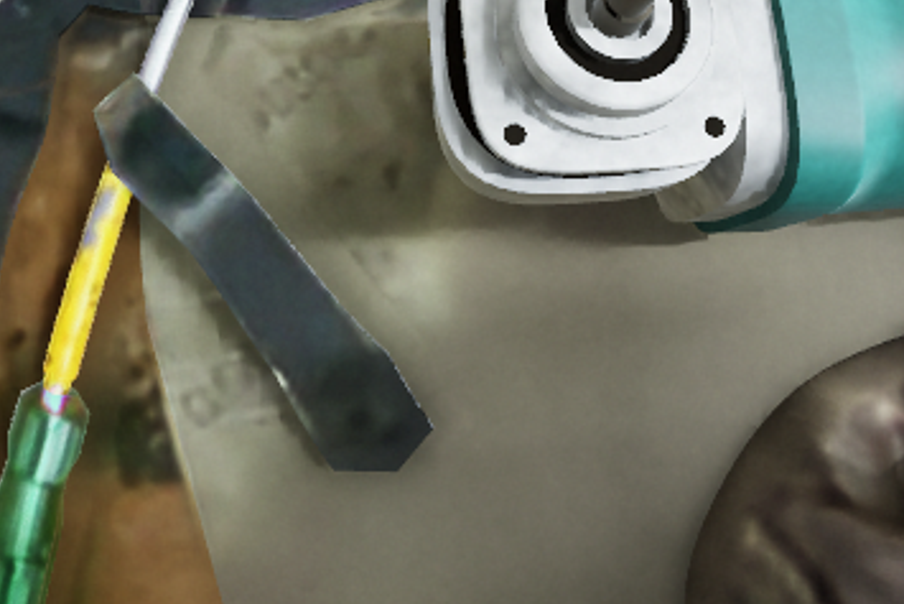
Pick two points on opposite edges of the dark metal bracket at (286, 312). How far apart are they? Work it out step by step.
Actual size: about 12.9 cm
Edge pixels: (119, 86), (400, 466)
Apparent size = sqrt((400 - 119)^2 + (466 - 86)^2) = 473 px
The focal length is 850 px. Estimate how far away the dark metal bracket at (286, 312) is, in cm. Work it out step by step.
Depth = focal length * actual size / apparent size = 850 * 12.9 / 473 = 23.2 cm
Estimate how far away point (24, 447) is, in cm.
20.9
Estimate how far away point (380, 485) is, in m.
0.236
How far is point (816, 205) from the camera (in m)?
0.171
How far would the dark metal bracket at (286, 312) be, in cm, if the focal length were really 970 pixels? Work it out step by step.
Depth = focal length * actual size / apparent size = 970 * 12.9 / 473 = 26.5 cm
